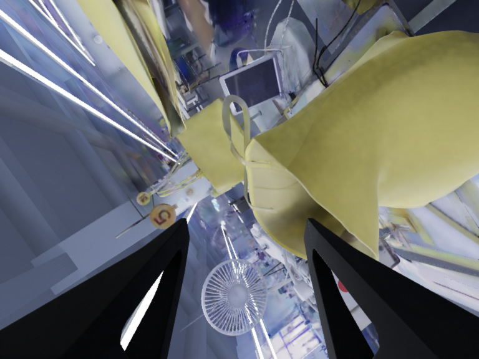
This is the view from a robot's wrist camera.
Operator: up or down, gripper frame, gripper line to point (365, 102), how far
Report lengths in inches. Count up as positive.
Robot: 1.3
Operator: Nearer to the end effector: point (377, 96) or point (330, 203)?
Robot: point (330, 203)
Operator: How big is the sideways gap from the hand to point (365, 102), and which way? Report lengths in inches. Positive means left.
Robot: -4.4
Operator: what's the forward distance to point (365, 102) from the fingertips along the approach axis
Report lengths in inches.
Robot: 5.3
